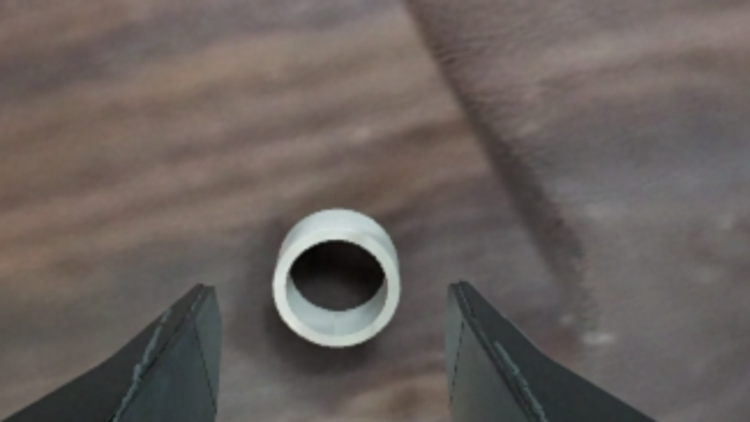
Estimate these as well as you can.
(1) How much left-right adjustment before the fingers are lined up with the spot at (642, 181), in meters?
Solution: right by 0.054
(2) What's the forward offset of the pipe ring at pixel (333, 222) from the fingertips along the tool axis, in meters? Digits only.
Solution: 0.018
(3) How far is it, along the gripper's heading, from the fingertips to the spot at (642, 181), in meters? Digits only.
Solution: 0.027
